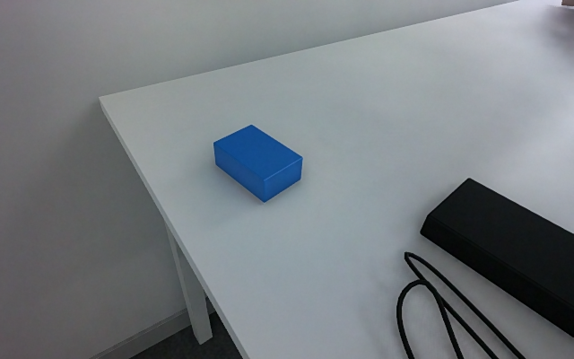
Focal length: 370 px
[request] Please check if the blue box located at 242,153's width goes beyond 0.05m.
Options: Yes | No
[reply] Yes
[request] Work out how long the blue box located at 242,153 is.
Options: 0.067m | 0.097m
[reply] 0.097m
[request] I'd like the distance from the camera to the blue box located at 242,153.
Options: 0.226m | 0.754m | 0.412m | 1.379m
[reply] 0.412m
